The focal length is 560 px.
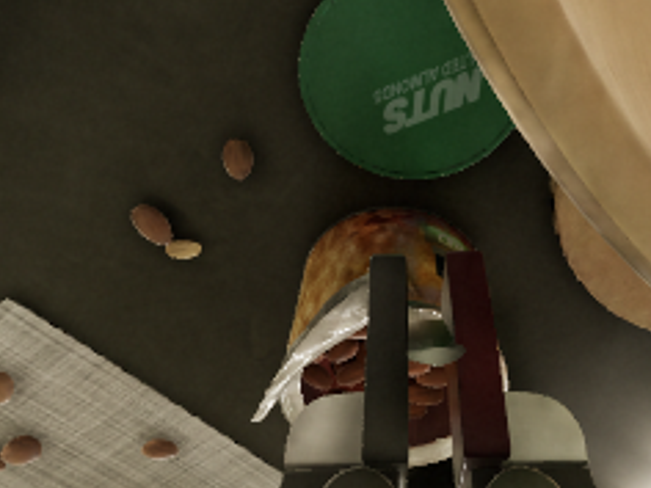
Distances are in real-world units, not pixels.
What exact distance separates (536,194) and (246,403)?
0.630ft

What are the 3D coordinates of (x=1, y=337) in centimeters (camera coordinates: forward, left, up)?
(30.7, 15.4, -4.1)

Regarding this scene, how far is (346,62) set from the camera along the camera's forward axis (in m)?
0.20

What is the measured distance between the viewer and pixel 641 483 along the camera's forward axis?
337 mm

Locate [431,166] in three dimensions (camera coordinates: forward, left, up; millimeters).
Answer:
(221, -45, 33)

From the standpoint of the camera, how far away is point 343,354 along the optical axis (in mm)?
224

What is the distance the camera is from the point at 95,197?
0.835ft

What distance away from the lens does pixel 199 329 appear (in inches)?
11.61

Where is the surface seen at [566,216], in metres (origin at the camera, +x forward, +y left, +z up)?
(0.224, -0.103, 0.013)

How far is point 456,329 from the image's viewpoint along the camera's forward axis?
97 mm

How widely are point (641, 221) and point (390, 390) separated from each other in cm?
4.8

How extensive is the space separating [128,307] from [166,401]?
63mm

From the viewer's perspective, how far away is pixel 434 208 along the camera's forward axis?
239 millimetres

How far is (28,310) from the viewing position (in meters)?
0.29

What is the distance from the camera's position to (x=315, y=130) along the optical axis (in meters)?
0.22
